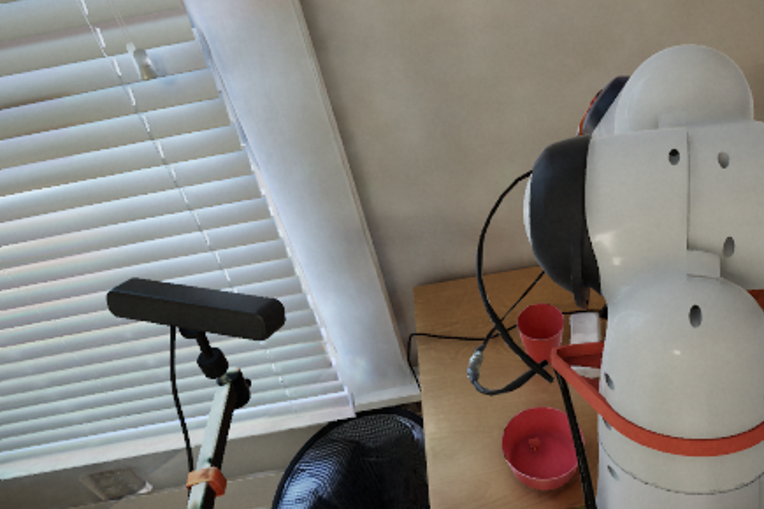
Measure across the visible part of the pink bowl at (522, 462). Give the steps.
Actual span ≈ 12.0 cm
Edges: (528, 409), (548, 489)
Span in pixels = √((548 − 528)² + (489 − 409)²) = 82 px
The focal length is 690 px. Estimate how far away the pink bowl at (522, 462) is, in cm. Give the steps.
Distance from the camera = focal length × actual span / span in pixels = 690 × 12.0 / 82 = 101.0 cm
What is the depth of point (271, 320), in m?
0.60
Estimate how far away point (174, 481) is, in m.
1.75
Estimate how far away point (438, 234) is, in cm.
127.7
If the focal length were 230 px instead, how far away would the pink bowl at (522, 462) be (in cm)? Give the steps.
Distance from the camera = focal length × actual span / span in pixels = 230 × 12.0 / 82 = 33.7 cm
